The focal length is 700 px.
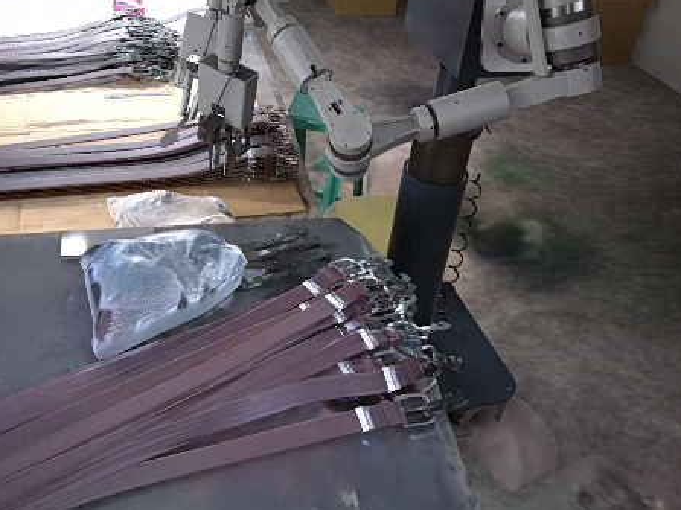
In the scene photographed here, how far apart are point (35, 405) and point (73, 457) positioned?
0.360 ft

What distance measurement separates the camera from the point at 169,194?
1.42 m

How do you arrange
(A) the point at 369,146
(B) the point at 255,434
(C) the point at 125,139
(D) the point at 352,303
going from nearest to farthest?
1. (B) the point at 255,434
2. (A) the point at 369,146
3. (D) the point at 352,303
4. (C) the point at 125,139

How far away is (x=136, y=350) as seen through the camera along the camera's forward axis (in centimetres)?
105.2

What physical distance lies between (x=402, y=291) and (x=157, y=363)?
421mm

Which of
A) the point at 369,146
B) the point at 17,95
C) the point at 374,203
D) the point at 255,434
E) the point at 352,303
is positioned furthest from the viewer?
the point at 374,203

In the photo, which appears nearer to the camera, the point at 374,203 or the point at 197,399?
the point at 197,399

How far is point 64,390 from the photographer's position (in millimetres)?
973

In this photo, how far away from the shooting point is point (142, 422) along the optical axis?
0.94 meters

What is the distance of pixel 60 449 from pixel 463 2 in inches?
39.97

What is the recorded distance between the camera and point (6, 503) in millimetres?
834

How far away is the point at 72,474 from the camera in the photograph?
87.2cm

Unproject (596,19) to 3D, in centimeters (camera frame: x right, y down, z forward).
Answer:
(36.9, -34.1, 103.1)

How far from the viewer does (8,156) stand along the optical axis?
58.13 inches

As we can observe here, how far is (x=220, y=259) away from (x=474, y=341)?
1102 millimetres

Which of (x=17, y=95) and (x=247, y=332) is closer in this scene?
(x=247, y=332)

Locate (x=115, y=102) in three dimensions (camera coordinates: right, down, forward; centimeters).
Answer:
(-58.7, -39.7, 180.5)

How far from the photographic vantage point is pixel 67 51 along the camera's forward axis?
1873mm

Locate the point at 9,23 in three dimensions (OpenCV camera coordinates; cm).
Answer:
(-103.1, -72.3, 214.9)

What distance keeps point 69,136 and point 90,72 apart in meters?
0.35

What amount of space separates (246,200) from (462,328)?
0.86 meters

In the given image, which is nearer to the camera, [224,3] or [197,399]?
[197,399]

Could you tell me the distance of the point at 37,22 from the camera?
85.84 inches
